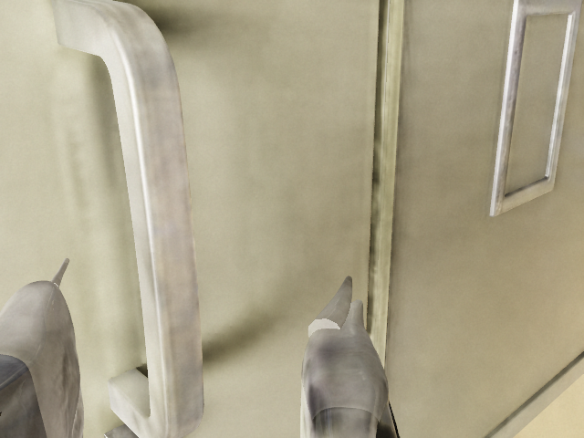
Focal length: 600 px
The spot at 428,86 and the spot at 289,158 differ in depth, and the closer of them is the spot at 289,158.
The spot at 168,172 and the spot at 227,242 differ in depth, and the closer of them is the spot at 168,172.
The spot at 138,241 and the spot at 209,321 differ in depth, and the closer of them is the spot at 138,241.
